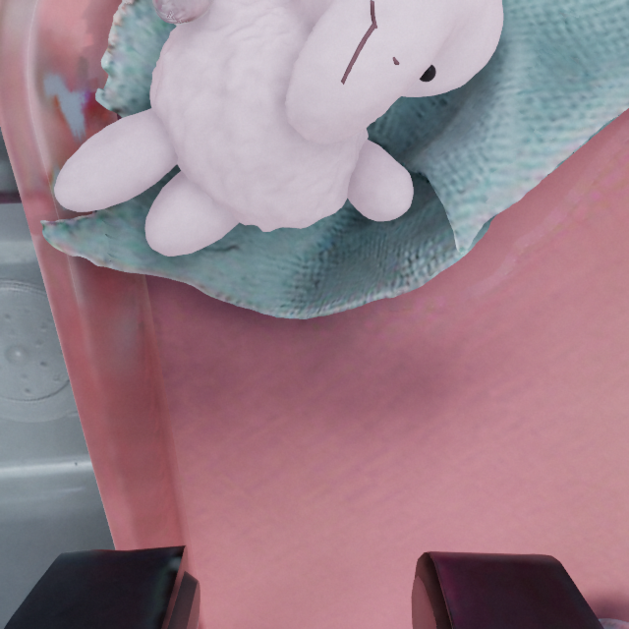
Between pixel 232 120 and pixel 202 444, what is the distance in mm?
104

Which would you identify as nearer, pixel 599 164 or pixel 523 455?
pixel 599 164

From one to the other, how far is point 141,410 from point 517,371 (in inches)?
4.18

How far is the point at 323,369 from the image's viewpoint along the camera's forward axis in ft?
0.54

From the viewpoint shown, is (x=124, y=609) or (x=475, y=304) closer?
(x=124, y=609)

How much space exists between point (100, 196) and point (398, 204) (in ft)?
0.17

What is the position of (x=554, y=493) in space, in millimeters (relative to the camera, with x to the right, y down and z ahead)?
(79, 59, 195)

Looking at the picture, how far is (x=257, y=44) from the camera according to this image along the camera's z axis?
0.310 ft

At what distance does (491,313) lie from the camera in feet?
0.53

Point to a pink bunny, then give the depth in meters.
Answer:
(283, 81), 0.095 meters

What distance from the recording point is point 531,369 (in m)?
0.17

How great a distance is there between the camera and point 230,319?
0.15m

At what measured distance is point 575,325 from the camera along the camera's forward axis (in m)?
0.17

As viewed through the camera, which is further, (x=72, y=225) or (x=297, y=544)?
(x=297, y=544)

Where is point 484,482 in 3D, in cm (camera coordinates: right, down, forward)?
(5.4, 5.4, 19.0)

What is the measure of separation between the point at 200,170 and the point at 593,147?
9.6 centimetres

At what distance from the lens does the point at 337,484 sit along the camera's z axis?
0.18 metres

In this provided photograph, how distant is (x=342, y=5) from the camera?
0.08 m
